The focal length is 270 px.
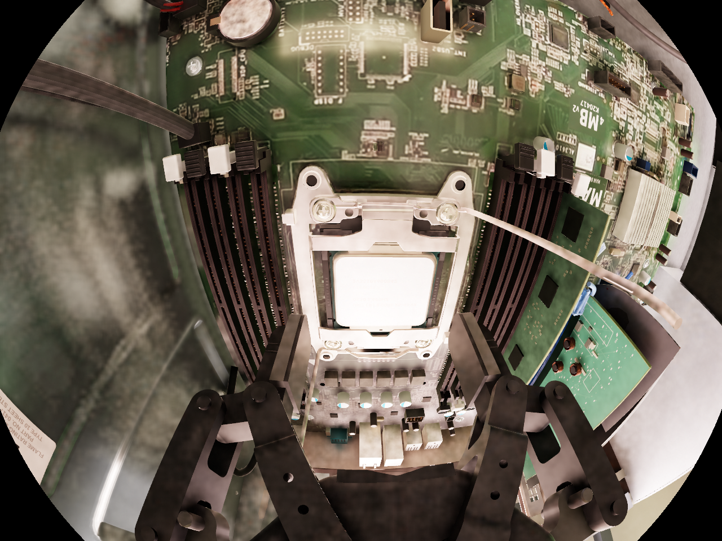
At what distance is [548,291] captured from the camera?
101mm

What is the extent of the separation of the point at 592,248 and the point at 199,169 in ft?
0.477

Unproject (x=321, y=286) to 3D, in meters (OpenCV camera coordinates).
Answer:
(-0.018, 0.007, 0.120)

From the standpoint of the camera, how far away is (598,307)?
0.098 metres

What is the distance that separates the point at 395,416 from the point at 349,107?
20.2 cm

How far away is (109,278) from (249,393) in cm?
6.2

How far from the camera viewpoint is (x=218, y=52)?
6.6cm

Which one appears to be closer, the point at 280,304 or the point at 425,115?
the point at 425,115

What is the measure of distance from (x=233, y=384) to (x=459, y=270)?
0.480 ft

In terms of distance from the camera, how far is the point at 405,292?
0.113m

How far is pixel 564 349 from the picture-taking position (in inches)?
4.91

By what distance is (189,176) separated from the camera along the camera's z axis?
75 millimetres

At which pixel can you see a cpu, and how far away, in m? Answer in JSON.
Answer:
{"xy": [402, 279], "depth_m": 0.109}

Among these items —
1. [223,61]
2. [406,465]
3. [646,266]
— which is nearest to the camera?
[223,61]

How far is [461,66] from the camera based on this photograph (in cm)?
7.1

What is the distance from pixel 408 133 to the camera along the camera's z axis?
0.086 metres

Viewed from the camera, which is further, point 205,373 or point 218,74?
point 205,373

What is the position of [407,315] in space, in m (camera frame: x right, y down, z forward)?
(0.021, 0.021, 0.119)
